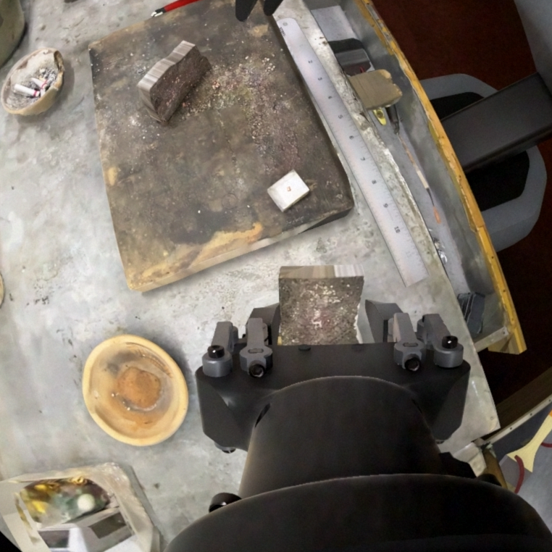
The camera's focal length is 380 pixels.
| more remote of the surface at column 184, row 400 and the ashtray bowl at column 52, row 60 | The ashtray bowl at column 52, row 60 |
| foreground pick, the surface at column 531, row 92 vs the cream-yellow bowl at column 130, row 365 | The cream-yellow bowl at column 130, row 365 |
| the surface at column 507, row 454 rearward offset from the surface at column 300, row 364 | 38.3 centimeters |
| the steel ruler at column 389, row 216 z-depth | 33.5 centimeters |
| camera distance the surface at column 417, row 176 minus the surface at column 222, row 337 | 42.9 centimeters |
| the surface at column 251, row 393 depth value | 10.9 centimeters |
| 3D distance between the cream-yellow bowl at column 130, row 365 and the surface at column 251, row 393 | 25.3 centimeters |
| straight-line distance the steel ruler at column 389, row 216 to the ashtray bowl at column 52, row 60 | 42.8 centimeters |
